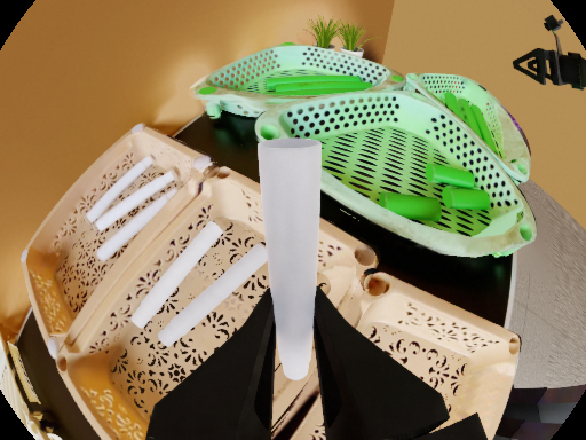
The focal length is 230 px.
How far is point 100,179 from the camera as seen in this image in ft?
0.861

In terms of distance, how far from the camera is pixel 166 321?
0.197m

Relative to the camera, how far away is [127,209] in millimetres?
256

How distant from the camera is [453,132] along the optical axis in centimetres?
28.8

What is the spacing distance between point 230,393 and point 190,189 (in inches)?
8.32

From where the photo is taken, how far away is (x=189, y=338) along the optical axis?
0.190 m

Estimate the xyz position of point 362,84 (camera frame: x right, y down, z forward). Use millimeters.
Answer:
(136, -266, 390)

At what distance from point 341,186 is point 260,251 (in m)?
0.098

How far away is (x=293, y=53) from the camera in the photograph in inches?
17.50

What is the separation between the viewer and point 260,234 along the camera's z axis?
243 millimetres

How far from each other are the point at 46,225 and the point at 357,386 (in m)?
0.402

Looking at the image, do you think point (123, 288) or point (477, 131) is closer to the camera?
point (123, 288)

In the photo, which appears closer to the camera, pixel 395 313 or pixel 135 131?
pixel 395 313

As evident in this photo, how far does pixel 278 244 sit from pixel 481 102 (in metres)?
0.670

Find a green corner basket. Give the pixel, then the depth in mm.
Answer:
(240, 87), 414 mm

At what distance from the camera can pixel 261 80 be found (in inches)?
17.16

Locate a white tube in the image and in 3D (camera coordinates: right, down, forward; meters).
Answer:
(299, 164), at (0.002, -0.015, 0.060)

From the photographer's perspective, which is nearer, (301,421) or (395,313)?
(301,421)

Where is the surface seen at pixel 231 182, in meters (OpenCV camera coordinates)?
(-0.060, -0.037, 0.222)
